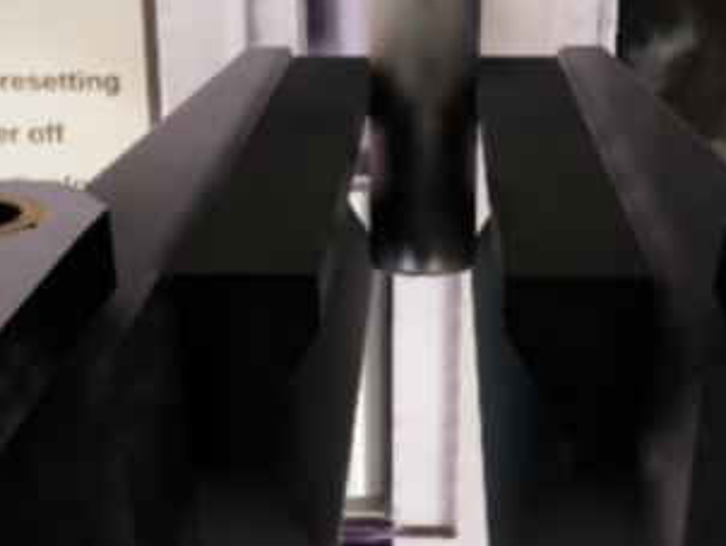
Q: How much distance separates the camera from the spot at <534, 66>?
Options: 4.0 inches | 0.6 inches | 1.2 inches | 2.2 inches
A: 4.0 inches
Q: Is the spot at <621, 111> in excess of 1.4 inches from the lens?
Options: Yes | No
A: Yes
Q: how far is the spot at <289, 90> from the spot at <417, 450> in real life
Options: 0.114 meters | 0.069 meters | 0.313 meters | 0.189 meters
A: 0.069 meters
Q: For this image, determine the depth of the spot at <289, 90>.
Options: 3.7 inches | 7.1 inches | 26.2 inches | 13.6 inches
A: 3.7 inches
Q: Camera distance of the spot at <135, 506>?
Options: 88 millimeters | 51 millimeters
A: 51 millimeters
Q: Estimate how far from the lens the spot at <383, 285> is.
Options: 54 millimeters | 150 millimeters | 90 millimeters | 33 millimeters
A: 150 millimeters
